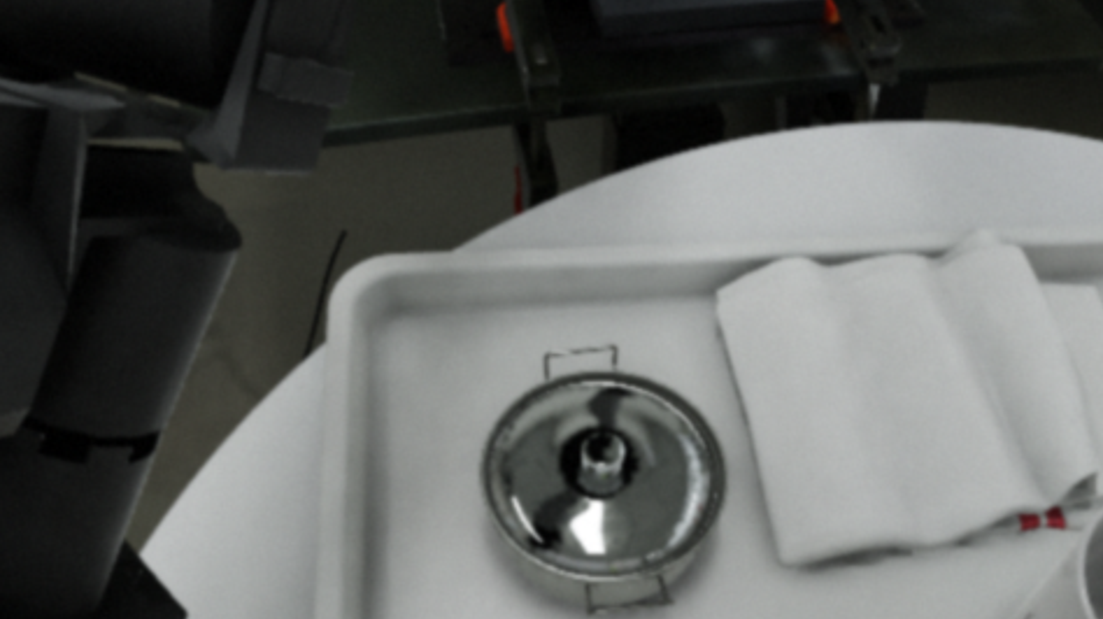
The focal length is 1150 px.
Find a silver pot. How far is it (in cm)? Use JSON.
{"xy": [615, 587], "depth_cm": 43.3}
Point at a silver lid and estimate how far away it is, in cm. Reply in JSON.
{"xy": [575, 445], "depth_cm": 45.0}
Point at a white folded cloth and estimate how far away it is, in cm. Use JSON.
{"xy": [964, 361], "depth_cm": 49.0}
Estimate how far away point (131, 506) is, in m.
0.264
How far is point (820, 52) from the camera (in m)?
0.665
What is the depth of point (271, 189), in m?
1.667
